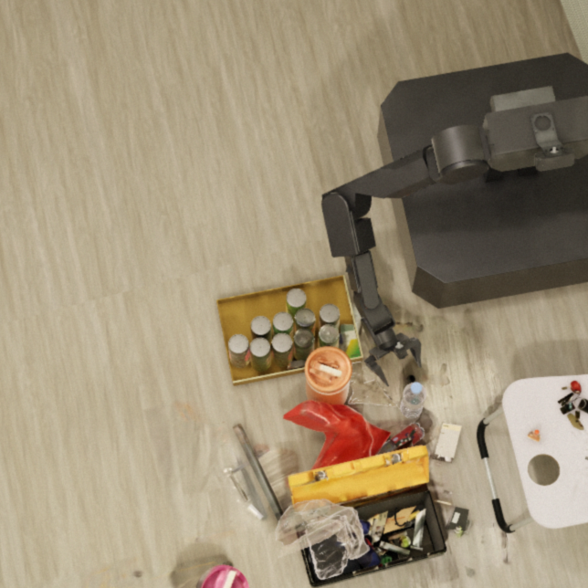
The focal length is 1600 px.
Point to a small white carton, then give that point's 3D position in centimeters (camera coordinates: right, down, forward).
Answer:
[451,430], at (42.9, 37.2, 436.7)

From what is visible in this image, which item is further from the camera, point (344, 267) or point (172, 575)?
point (344, 267)

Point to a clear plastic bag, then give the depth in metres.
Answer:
[320, 528], 3.996 metres

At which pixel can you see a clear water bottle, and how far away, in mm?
[411,411], 4320 mm

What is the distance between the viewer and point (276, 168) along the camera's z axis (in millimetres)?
4642

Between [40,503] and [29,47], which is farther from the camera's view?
[29,47]

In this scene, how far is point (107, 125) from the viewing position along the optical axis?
4.69 metres

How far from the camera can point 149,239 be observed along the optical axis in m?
4.57

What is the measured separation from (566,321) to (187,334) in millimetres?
1059

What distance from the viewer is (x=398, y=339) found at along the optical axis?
423.3 centimetres

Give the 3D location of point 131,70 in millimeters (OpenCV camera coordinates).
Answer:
(-483, -661, 4747)

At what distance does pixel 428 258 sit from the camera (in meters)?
4.28

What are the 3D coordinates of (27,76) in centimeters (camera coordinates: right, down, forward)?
(-78.8, -64.4, 474.2)

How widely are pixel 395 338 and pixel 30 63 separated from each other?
4.682 feet

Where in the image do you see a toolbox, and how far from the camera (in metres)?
[336,486], 4.169 metres

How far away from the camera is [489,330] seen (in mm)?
4479

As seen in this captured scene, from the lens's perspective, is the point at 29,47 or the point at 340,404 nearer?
the point at 340,404

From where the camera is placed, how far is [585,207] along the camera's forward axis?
14.198ft

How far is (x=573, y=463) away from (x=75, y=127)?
68.57 inches

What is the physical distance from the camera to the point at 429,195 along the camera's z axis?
170.83 inches

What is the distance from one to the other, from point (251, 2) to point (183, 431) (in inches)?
52.72

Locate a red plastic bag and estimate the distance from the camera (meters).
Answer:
(346, 435), 4.273 meters
